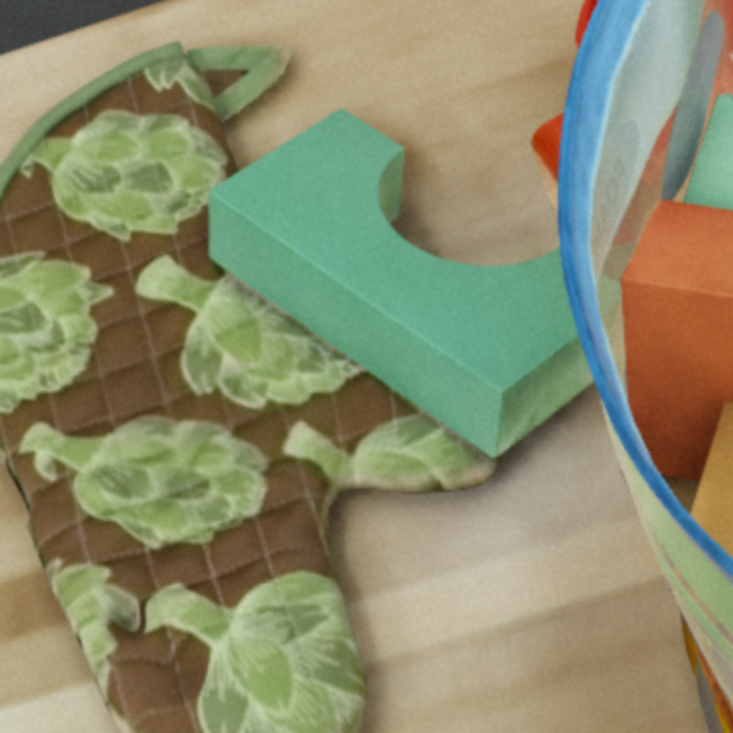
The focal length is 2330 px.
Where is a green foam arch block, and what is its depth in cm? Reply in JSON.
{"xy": [463, 376], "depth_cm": 83.4}
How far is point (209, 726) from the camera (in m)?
0.815
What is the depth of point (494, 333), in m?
0.843
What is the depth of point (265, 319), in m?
0.905
